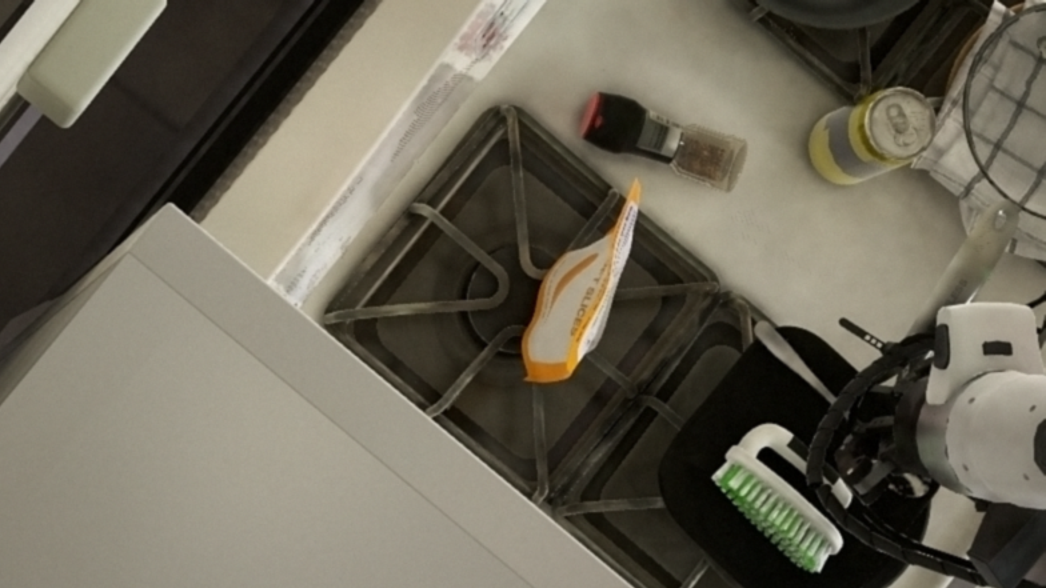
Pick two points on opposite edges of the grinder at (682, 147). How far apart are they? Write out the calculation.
Actual size ≈ 12.3 cm
Edges: (585, 113), (743, 168)
Apparent size = √((743 - 585)² + (168 - 113)²) = 167 px
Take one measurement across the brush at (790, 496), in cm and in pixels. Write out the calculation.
Actual size ≈ 10.4 cm
Edges: (737, 444), (841, 547)
Apparent size = √((841 - 737)² + (547 - 444)²) = 146 px
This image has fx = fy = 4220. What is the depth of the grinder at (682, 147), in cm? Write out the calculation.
Distance = focal length · actual size / apparent size = 4220 · 12.3 / 167 = 310.8 cm
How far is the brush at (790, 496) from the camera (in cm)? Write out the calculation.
Distance = focal length · actual size / apparent size = 4220 · 10.4 / 146 = 300.6 cm
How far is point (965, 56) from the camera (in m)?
3.139
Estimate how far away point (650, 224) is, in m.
3.130
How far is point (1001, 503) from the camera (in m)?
2.845
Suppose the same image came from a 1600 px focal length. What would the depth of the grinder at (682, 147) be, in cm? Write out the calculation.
Distance = focal length · actual size / apparent size = 1600 · 12.3 / 167 = 117.8 cm
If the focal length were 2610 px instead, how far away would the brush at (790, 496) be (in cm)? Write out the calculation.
Distance = focal length · actual size / apparent size = 2610 · 10.4 / 146 = 185.9 cm
